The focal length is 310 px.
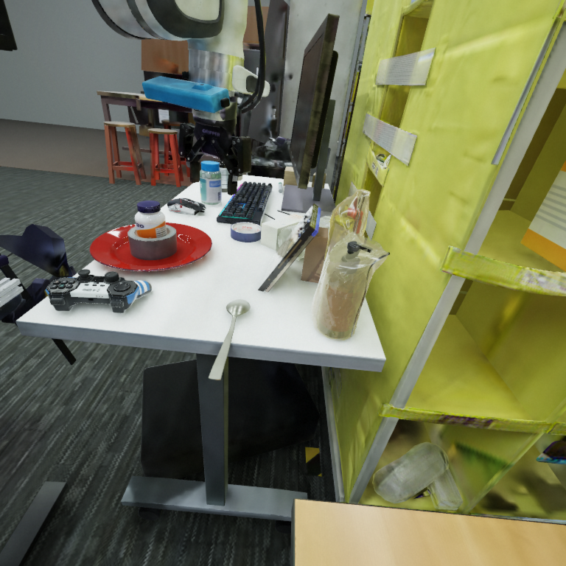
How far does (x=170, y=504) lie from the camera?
0.843m

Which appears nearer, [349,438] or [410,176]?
[410,176]

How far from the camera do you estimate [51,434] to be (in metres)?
1.064

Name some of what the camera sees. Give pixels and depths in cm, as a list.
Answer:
- dvd case [310,220]: 56.1 cm
- black lit keyboard [250,211]: 94.1 cm
- red plate [110,254]: 66.9 cm
- black monitor [320,72]: 73.2 cm
- bottle [356,275]: 44.1 cm
- duct tape roll [163,248]: 68.2 cm

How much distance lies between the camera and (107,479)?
3.160 feet

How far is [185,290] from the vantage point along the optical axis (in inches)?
23.70

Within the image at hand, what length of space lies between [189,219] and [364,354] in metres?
0.668

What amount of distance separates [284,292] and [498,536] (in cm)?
45.4

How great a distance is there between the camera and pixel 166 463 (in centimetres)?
90.7

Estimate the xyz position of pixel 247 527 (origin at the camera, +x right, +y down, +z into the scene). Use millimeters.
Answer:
(-102, 712, 895)

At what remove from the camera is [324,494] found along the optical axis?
0.990 m

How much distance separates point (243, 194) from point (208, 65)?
0.645 m

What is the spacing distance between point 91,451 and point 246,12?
1.269 m

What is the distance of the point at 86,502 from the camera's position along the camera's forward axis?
0.905 metres

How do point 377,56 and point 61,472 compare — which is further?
point 61,472

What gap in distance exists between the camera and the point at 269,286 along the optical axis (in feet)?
2.018

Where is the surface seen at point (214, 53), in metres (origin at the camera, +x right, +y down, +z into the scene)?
(-0.101, -0.340, 0.454)

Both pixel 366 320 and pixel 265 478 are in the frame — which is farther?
pixel 265 478
